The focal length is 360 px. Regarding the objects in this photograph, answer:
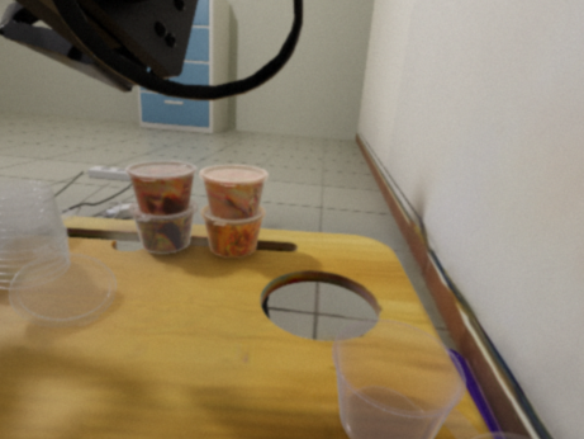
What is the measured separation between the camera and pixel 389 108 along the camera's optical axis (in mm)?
1469

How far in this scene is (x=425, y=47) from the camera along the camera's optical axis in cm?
97.7

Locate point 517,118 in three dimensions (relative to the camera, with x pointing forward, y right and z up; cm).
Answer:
(45.7, 29.0, 13.0)

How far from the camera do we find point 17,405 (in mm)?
153

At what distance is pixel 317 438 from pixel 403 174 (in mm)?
1019

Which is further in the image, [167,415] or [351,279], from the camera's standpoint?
[351,279]

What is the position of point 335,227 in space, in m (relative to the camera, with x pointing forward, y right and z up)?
(1.006, 0.121, -0.023)

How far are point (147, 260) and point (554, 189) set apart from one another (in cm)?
40.1

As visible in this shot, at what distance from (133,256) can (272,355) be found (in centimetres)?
15.2

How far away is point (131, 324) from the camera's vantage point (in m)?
0.206

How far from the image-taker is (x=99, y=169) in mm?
1296

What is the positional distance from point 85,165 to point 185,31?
5.096 ft

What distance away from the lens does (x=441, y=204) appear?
71.5 centimetres

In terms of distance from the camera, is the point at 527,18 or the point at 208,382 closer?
the point at 208,382

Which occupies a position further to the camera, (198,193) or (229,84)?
(198,193)

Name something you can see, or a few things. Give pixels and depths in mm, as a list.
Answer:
- filled cup [161,182]: 263 mm
- clear plastic cup [399,388]: 172 mm

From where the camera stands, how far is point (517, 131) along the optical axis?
1.490 ft

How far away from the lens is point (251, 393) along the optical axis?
16.6 centimetres
